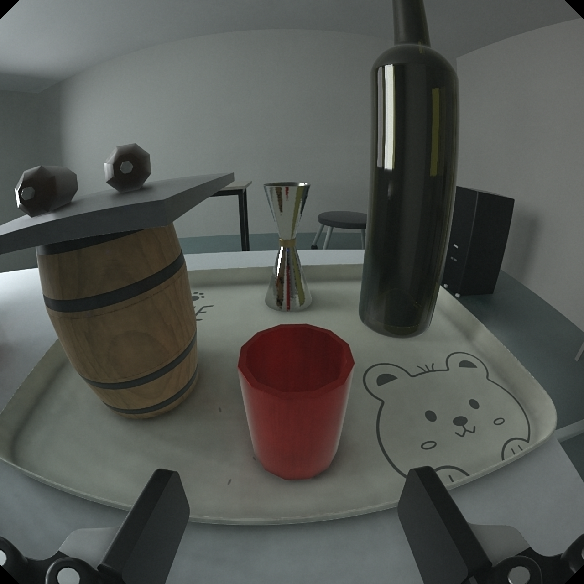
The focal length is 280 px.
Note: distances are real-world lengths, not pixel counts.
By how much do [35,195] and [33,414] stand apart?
0.164 meters

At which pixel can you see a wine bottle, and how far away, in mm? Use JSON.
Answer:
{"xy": [414, 200], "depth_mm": 166}

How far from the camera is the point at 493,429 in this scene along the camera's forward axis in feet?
0.413

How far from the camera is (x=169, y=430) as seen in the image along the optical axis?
139 millimetres

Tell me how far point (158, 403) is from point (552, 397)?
1.642 meters

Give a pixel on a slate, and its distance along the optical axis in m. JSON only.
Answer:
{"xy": [29, 232], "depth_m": 0.054}

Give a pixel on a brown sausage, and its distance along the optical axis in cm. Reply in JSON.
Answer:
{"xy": [53, 190], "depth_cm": 8.1}

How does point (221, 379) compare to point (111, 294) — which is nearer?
point (111, 294)

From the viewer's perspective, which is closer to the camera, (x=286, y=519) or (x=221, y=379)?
(x=286, y=519)

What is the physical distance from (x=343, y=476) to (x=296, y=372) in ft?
0.199

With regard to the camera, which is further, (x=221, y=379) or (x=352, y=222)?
(x=352, y=222)

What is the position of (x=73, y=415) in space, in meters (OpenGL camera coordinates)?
(-0.151, -0.085, -0.134)

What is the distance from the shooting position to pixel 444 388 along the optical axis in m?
0.164

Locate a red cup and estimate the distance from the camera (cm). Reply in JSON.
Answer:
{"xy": [283, 407], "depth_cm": 8.6}

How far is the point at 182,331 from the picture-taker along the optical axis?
0.469 feet

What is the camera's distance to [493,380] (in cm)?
16.3

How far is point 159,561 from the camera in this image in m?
0.038

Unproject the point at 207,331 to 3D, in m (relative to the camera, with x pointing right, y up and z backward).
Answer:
(-0.074, -0.035, -0.230)

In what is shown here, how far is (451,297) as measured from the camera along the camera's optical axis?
243 millimetres

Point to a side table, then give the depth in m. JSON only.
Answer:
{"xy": [234, 190], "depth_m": 1.688}

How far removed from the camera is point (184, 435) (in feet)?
0.446

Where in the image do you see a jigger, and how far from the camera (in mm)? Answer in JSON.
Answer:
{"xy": [286, 268], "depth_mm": 251}

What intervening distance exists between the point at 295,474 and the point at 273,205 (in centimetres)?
19.7
